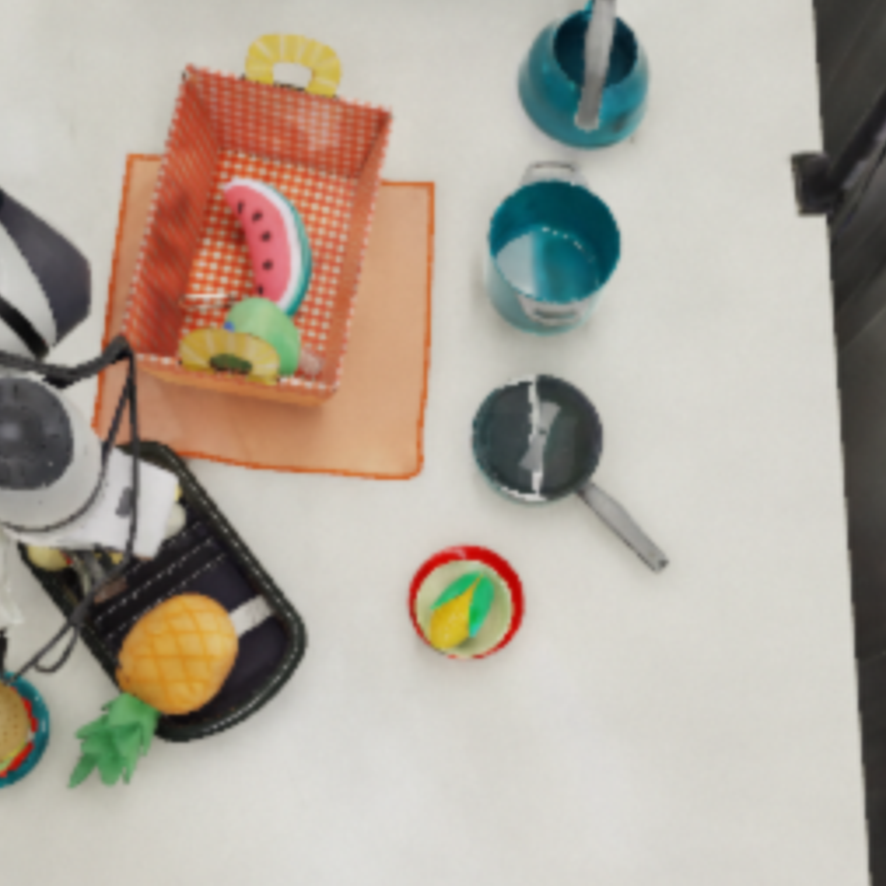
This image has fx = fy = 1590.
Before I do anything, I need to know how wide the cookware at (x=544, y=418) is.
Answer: 0.11m
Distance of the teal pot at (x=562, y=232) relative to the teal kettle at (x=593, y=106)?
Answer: 0.12m
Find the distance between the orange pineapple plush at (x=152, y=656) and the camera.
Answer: 1.24m
